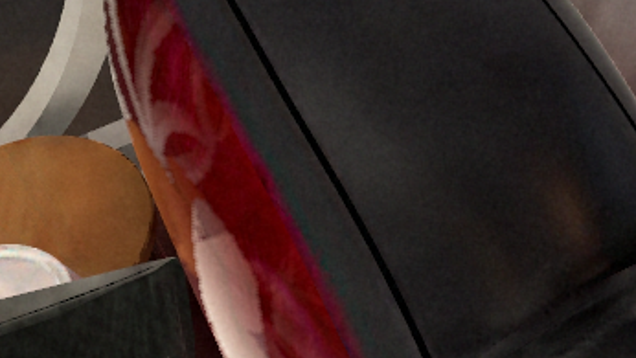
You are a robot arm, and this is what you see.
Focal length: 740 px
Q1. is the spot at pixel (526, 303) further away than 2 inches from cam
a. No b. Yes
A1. b

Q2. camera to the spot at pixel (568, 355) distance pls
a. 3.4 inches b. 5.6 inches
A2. b

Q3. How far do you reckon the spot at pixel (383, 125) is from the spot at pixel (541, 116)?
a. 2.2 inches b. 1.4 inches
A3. b

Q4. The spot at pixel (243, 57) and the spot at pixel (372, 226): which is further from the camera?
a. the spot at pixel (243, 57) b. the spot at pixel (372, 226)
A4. a

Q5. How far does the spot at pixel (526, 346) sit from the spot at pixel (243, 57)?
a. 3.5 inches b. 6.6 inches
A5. a

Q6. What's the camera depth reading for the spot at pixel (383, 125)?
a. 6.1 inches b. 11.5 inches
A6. a

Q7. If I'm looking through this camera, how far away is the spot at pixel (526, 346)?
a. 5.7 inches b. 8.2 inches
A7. a

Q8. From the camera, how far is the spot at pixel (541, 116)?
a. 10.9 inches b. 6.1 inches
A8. b

